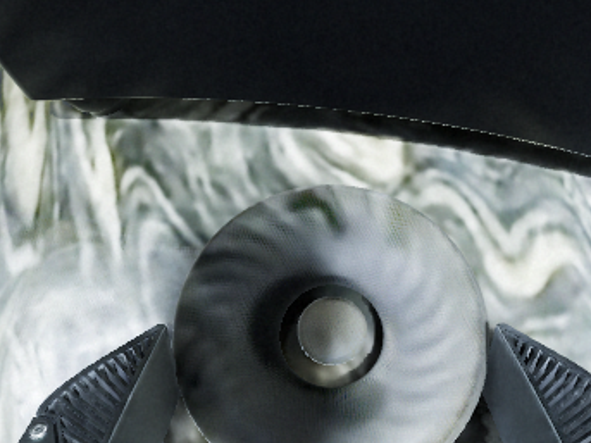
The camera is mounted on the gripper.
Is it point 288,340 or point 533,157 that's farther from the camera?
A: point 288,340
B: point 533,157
B: point 533,157

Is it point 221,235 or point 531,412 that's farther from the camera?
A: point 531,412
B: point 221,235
B: point 221,235

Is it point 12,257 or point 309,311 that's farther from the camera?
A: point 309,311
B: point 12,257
B: point 12,257

